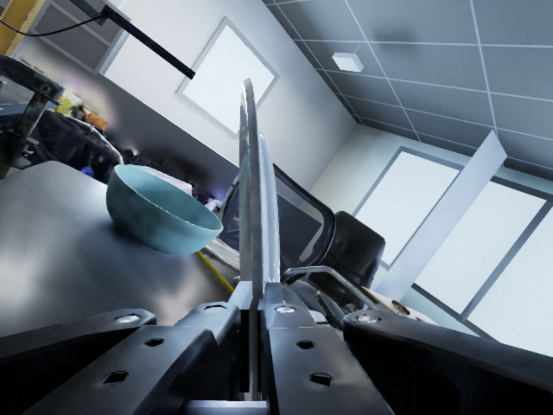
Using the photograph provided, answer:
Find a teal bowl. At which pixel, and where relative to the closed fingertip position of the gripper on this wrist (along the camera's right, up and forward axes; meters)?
(143,201), offset (-0.151, 0.046, 0.232)

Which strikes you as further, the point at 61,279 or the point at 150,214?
the point at 150,214

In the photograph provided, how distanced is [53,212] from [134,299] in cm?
15.0

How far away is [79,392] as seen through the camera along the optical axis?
3.0cm

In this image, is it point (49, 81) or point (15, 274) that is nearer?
point (15, 274)

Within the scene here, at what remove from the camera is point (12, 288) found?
21.1 centimetres

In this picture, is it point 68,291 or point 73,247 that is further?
point 73,247

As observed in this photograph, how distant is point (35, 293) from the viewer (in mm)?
220

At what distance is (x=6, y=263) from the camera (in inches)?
8.97

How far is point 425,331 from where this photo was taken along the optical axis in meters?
0.057

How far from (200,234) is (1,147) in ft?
0.940

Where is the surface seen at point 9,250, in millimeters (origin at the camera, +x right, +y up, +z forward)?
(-219, -35, 241)

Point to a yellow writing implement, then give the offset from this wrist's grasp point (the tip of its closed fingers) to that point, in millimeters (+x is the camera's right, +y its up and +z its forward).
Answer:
[204, 260], offset (-109, -46, 353)

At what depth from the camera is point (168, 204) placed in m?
0.505

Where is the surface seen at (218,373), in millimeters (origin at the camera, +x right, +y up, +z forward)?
(-10, -29, 51)

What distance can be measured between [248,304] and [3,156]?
1.577 ft

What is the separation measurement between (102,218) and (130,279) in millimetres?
132

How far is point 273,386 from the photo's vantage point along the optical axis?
32 mm

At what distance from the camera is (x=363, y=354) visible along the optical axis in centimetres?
6.0
